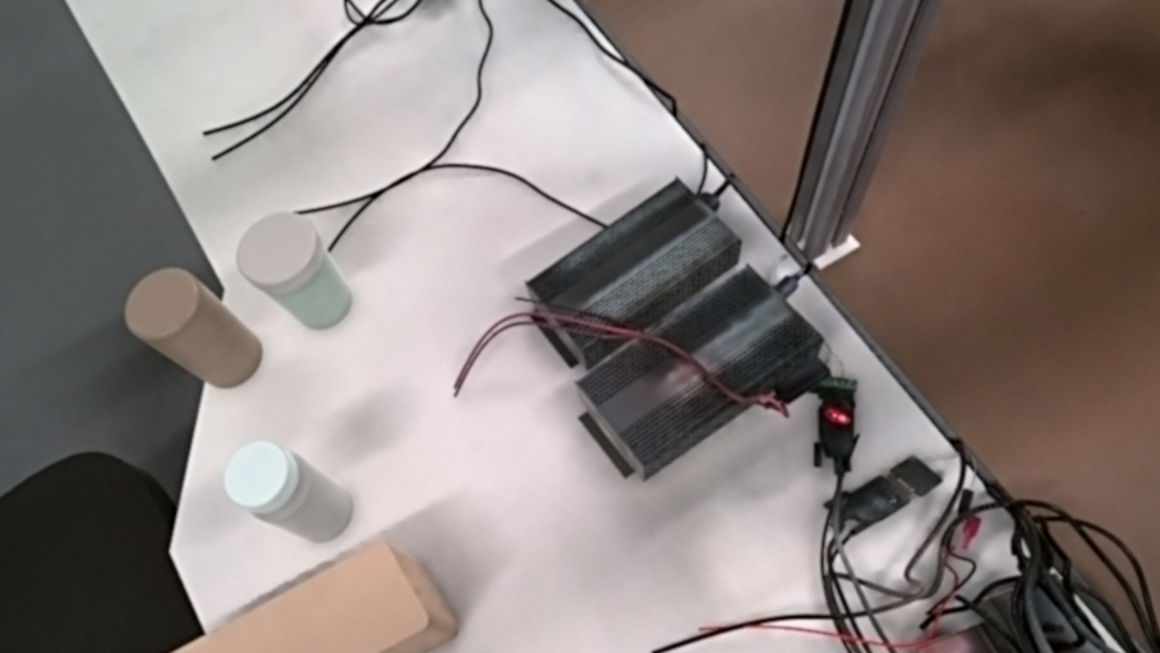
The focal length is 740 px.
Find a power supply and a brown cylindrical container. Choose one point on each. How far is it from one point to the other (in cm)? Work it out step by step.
Power supply: pixel (634, 414), depth ≈ 64.3 cm
Brown cylindrical container: pixel (169, 300), depth ≈ 68.5 cm
Offset in the image plane ≈ 43.5 cm
Depth offset = 68.5 - 64.3 = 4.2 cm
Total distance = sqrt(offset in the image plane^2 + depth offset^2) = sqrt(43.5^2 + 4.2^2) = 43.7 cm
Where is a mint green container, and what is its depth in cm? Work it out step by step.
Position in the image: (314, 298)
Opposite edges: (252, 224), (344, 316)
Apparent size = sqrt((344 - 252)^2 + (316 - 224)^2) = 130 px
Physical size ≈ 13.0 cm
Depth = focal length * physical size / apparent size = 740 * 13.0 / 130 = 74.0 cm
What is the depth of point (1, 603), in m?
1.016
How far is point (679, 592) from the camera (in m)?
0.631
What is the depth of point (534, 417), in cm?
71.7
